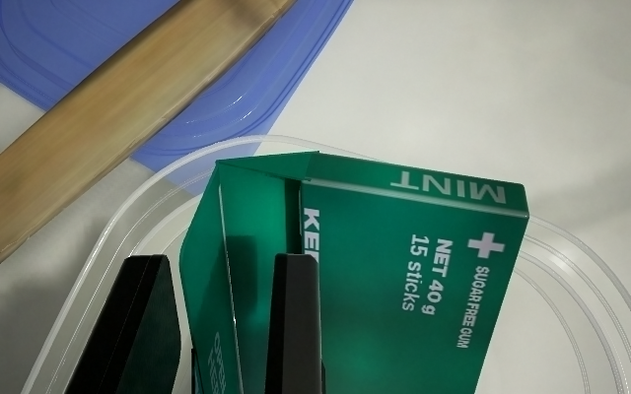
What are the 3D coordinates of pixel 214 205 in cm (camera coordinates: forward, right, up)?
(10.7, -1.8, -0.2)

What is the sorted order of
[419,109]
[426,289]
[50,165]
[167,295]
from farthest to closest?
1. [419,109]
2. [50,165]
3. [426,289]
4. [167,295]

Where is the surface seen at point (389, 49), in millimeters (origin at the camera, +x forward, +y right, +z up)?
(195, 25, 49)

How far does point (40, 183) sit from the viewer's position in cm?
17.0

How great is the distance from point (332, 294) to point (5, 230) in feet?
0.34

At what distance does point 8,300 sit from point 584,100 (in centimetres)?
19.1

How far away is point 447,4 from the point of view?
7.82 inches

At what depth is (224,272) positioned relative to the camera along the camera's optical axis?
0.12m

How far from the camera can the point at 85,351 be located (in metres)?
0.07

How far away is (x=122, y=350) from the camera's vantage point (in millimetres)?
71

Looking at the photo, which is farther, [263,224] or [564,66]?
[564,66]

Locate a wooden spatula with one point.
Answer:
[121, 120]

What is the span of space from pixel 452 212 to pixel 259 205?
3.7cm

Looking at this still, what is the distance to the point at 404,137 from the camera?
189mm

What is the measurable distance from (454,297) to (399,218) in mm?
22

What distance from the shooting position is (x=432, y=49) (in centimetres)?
19.5

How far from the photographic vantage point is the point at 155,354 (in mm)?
83

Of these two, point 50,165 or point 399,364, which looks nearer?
point 399,364
